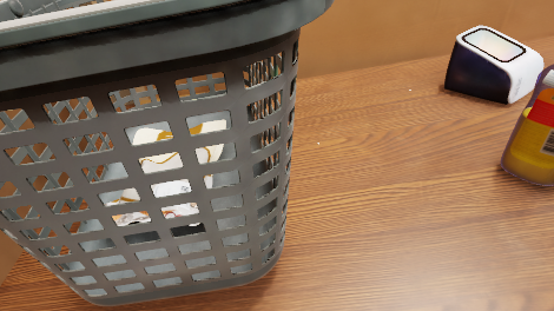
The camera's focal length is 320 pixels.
i need the depth for the barcode scanner at <470, 71>
In m, please. Leave out the unit. -> 0.584
If I drew a straight line from the barcode scanner at <470, 71> to point <459, 125>, how long would it be (m)? Leave out the unit. -> 0.108
Which is nearer to the camera, would you say: point <523, 121> or point <459, 125>? -> point <523, 121>
